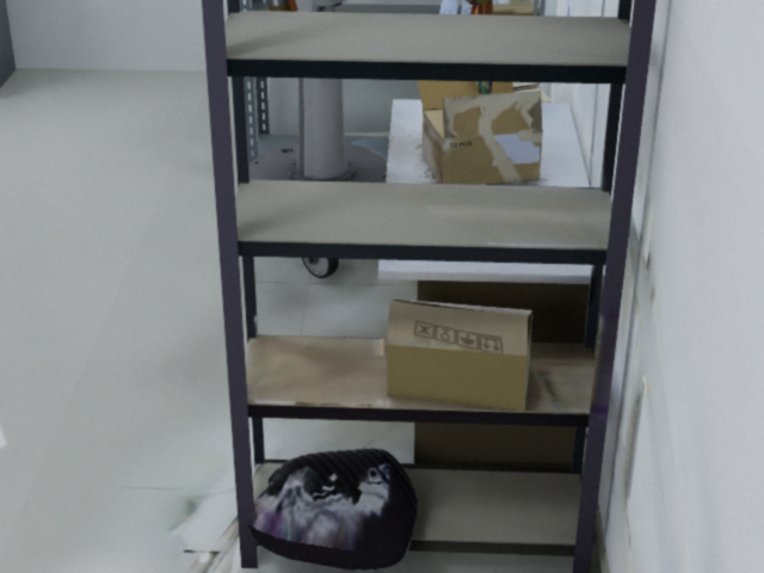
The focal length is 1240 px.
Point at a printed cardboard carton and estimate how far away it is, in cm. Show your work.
Location: (418, 361)
Opposite edges: (386, 348), (529, 360)
Size in pixels = sqrt((529 - 386)**2 + (360 - 348)**2) = 144 px
True size ~ 34.1 cm
Distance = focal length * true size / size in pixels = 1240 * 34.1 / 144 = 293.6 cm
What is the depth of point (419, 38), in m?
2.677
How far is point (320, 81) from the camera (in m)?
4.368
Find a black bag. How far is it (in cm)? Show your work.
Location: (377, 512)
Opposite edges: (261, 492), (416, 518)
Size in pixels = sqrt((416 - 261)**2 + (518 - 492)**2) = 157 px
True size ~ 41.5 cm
Distance = focal length * true size / size in pixels = 1240 * 41.5 / 157 = 327.8 cm
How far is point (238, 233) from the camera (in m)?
2.815
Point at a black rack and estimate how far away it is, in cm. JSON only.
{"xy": [560, 503], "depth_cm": 333.2}
